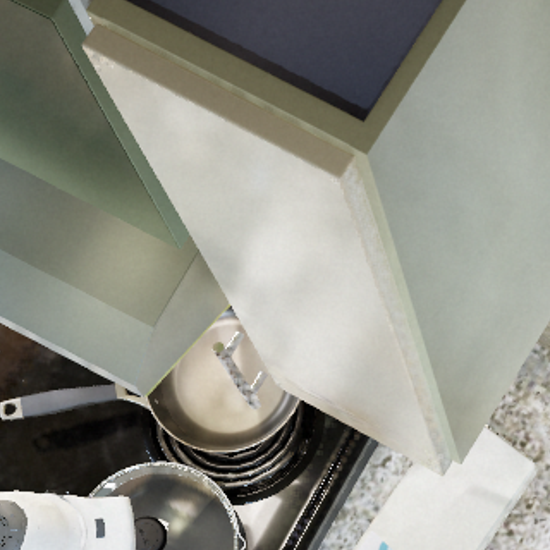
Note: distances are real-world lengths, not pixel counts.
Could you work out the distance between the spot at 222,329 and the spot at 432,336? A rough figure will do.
1.0 m

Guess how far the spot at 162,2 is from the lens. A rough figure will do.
1.3 m

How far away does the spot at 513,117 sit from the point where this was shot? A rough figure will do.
1.5 m

